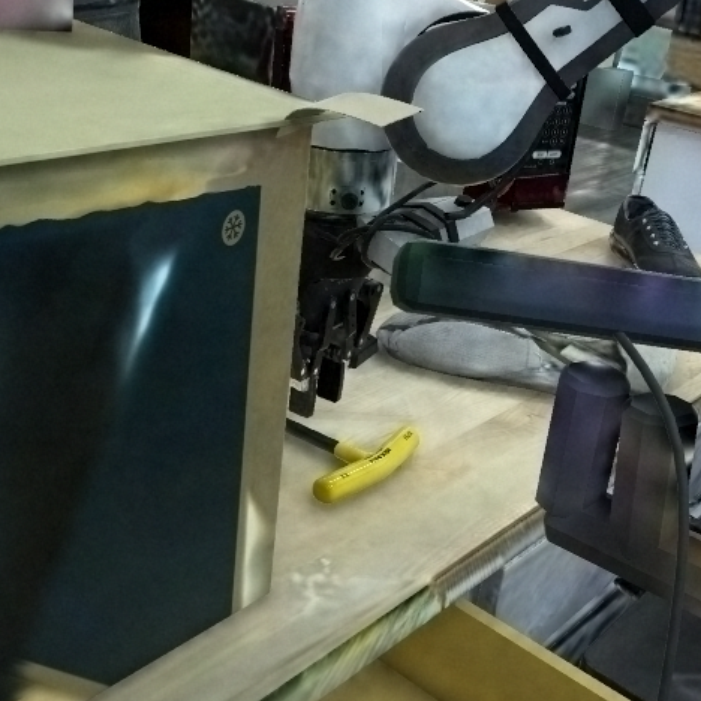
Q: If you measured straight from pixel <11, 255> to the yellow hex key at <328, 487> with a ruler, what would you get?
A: About 15.4 in.
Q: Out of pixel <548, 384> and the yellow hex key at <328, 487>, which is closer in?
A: The yellow hex key at <328, 487> is closer to the camera.
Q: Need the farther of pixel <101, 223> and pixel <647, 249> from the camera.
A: Looks like pixel <647, 249>.
